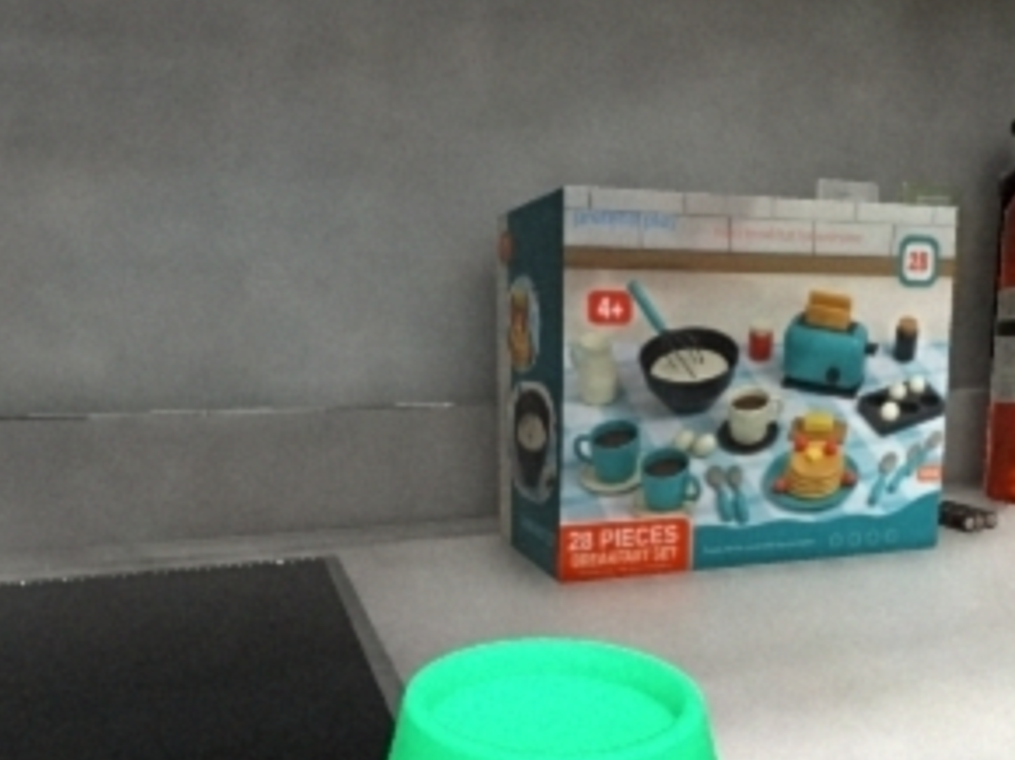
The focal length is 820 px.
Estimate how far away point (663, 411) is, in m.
0.507
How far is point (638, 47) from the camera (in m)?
0.666
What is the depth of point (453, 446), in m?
0.632
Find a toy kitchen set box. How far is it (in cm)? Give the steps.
Location: (771, 439)
Edges: (500, 385), (945, 385)
Size in pixels = 945 - 500 = 445 px
Physical size ≈ 30.5 cm
Depth = focal length * physical size / size in pixels = 820 * 30.5 / 445 = 56.2 cm
